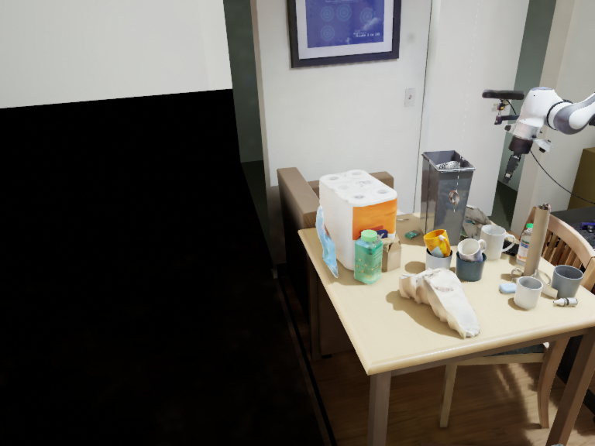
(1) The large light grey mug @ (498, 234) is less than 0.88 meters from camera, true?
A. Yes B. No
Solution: B. No
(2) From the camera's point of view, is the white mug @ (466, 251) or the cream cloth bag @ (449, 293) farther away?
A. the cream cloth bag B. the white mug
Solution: B. the white mug
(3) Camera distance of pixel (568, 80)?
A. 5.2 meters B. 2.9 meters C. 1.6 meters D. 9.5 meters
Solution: B. 2.9 meters
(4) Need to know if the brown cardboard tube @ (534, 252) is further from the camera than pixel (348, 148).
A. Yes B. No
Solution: B. No
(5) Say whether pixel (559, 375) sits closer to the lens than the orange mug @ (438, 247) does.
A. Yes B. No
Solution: B. No
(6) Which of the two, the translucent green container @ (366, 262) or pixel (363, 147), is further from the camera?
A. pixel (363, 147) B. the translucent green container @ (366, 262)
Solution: A. pixel (363, 147)
